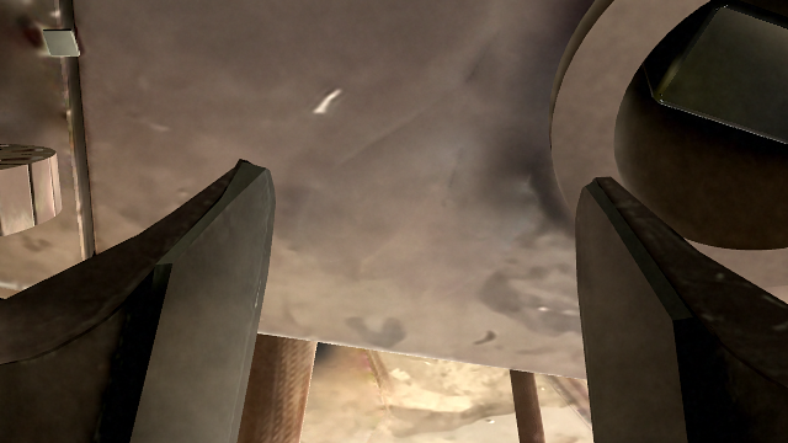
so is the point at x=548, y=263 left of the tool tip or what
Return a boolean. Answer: False
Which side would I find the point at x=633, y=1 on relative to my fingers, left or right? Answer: Looks like right.
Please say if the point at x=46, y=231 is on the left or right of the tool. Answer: My answer: left.
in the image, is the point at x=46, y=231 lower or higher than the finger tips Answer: In the image, the point at x=46, y=231 appears lower than the finger tips.
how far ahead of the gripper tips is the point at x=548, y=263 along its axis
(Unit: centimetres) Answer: 6.9 centimetres in the pointing direction.
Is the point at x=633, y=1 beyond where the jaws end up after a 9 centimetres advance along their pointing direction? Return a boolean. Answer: False
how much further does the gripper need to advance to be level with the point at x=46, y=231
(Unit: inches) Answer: It's 2.8 inches.
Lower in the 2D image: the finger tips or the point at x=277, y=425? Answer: The point at x=277, y=425 is lower in the 2D image.
